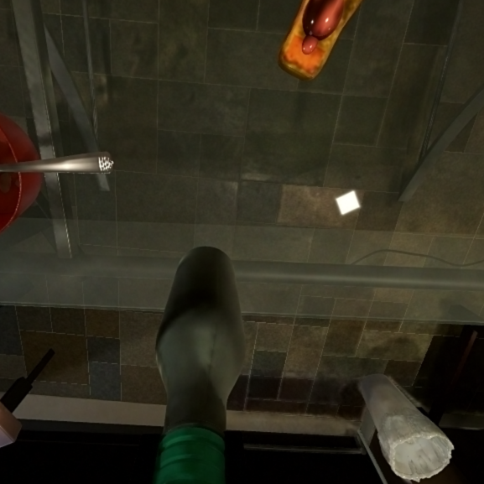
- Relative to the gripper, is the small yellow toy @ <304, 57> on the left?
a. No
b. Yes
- a.
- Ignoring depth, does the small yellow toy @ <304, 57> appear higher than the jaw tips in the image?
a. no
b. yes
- b.
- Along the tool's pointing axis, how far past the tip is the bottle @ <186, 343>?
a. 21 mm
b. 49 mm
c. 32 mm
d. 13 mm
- c.
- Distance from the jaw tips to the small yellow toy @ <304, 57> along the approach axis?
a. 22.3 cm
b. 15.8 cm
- b.
